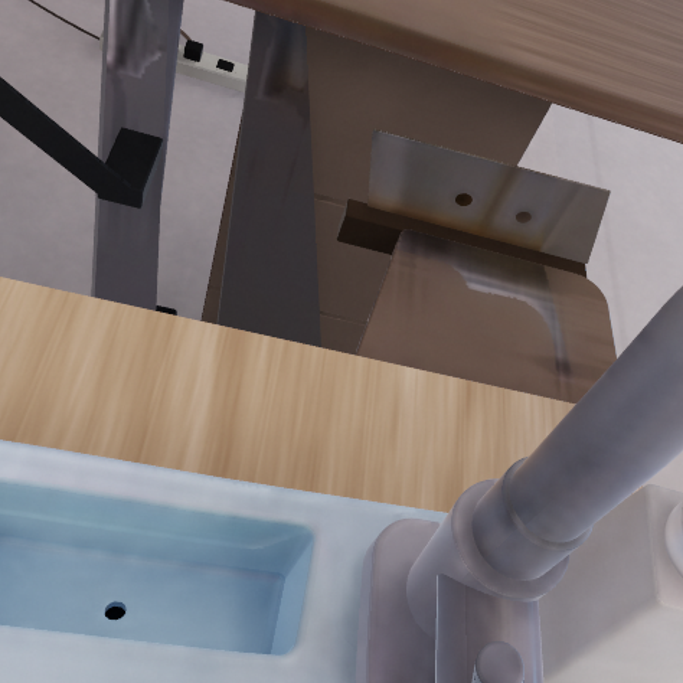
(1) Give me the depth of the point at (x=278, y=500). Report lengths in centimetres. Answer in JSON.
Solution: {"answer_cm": 23.2}
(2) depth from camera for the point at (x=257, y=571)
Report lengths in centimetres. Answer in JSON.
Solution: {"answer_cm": 25.6}
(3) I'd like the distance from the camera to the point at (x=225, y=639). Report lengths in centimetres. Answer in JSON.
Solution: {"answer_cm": 24.4}
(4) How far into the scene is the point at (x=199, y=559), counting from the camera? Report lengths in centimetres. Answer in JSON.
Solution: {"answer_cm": 25.2}
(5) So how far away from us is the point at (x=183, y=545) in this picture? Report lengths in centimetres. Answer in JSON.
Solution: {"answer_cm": 24.4}
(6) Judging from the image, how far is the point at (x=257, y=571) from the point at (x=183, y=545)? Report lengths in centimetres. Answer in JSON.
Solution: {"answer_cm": 2.6}
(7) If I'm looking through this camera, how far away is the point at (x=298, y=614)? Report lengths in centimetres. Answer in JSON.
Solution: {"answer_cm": 21.9}
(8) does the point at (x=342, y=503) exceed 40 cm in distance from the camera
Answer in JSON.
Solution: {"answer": false}
